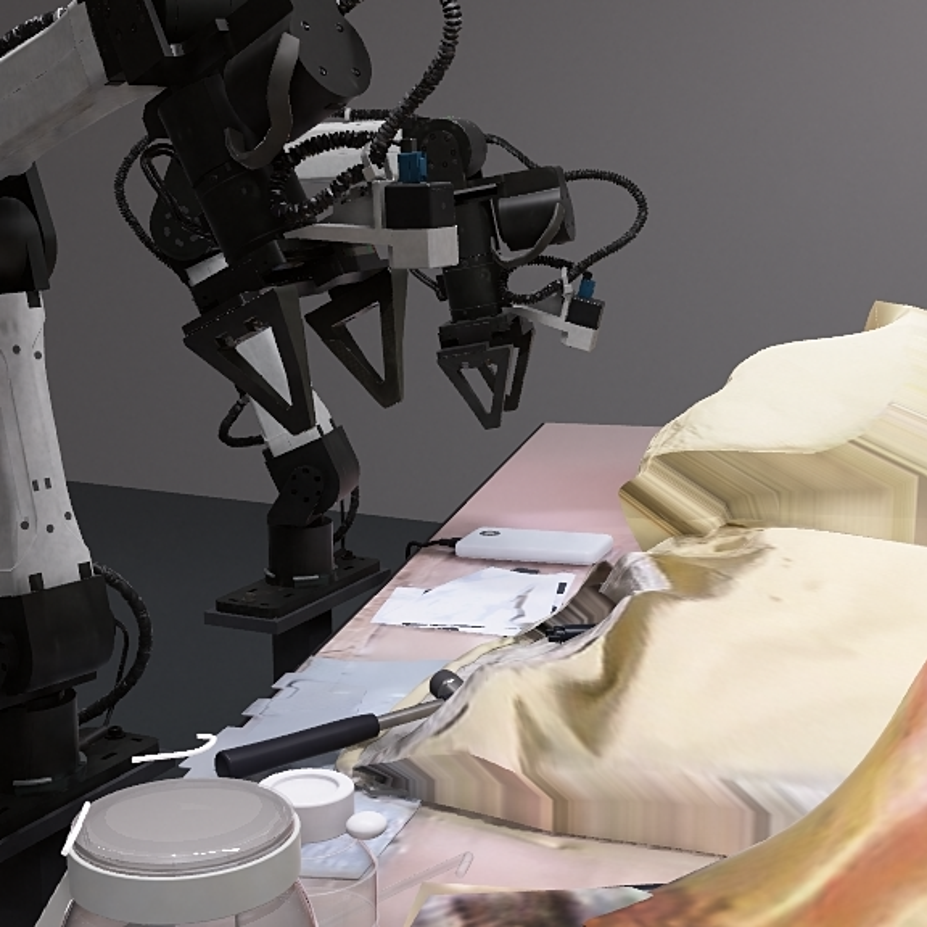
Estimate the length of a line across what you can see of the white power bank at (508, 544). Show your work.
Actual size ≈ 21.9 cm
Edge pixels: (408, 542), (611, 548)
Size in the image = √((611 − 408)² + (548 − 542)²) = 203 px
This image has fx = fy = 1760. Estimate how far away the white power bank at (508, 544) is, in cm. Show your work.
Distance from the camera = focal length × actual size ÷ size in the image = 1760 × 21.9 ÷ 203 = 189.9 cm
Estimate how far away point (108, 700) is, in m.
1.28
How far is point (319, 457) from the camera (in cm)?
165.6
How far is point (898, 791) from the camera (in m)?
0.60
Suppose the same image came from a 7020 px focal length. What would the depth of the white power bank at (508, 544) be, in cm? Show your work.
Distance from the camera = focal length × actual size ÷ size in the image = 7020 × 21.9 ÷ 203 = 757.3 cm
